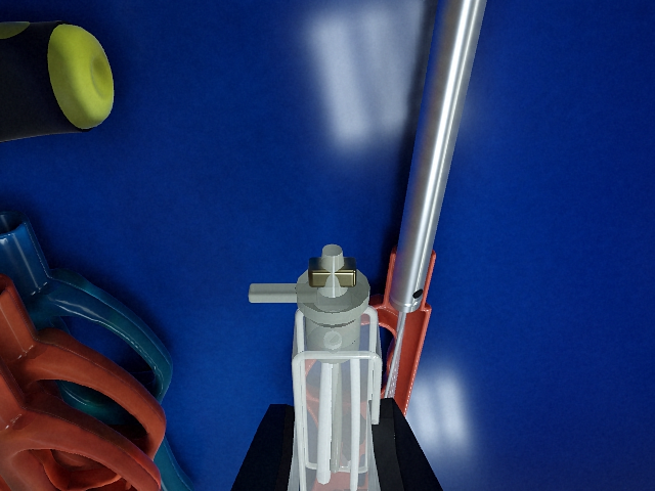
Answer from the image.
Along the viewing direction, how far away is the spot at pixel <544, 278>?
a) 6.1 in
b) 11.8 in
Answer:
a
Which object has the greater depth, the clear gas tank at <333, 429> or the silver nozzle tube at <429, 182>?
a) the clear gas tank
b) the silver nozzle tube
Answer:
b
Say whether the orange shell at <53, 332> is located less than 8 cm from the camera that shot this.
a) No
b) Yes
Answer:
a
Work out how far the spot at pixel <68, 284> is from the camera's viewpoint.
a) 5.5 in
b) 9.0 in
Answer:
a
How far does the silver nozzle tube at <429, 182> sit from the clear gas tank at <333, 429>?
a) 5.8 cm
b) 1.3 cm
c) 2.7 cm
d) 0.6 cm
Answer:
a
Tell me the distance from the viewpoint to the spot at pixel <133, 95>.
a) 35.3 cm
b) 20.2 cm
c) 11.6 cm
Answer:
c
